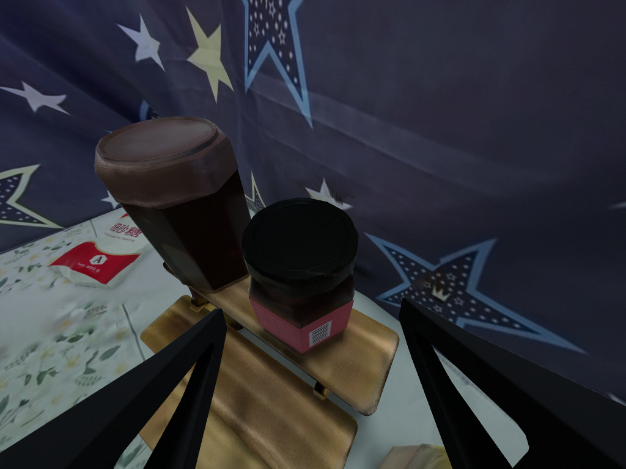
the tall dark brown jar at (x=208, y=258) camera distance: 152 mm
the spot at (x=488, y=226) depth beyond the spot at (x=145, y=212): 56 mm
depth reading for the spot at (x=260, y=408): 168 mm
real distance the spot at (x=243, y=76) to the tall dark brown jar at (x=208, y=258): 229 mm
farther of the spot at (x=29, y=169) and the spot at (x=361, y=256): The spot at (x=29, y=169)
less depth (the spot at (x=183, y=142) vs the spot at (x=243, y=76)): The spot at (x=183, y=142)
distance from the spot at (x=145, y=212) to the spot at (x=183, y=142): 44 mm
